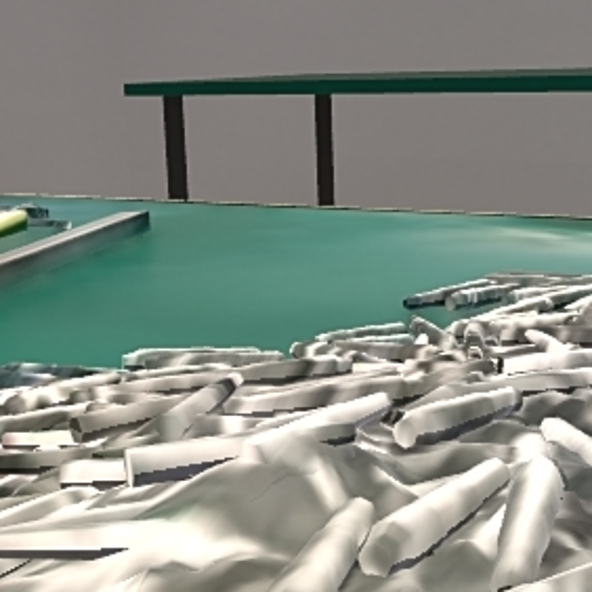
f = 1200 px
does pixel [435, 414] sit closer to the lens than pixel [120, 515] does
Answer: no
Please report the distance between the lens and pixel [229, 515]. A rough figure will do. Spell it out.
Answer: eleven centimetres
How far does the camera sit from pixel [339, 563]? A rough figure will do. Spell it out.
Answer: ten centimetres
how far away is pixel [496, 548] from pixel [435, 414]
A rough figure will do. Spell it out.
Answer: three centimetres
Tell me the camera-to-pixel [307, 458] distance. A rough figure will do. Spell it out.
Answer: twelve centimetres
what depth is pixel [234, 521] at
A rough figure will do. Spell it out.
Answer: eleven centimetres
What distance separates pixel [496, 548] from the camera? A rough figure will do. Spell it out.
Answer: ten centimetres
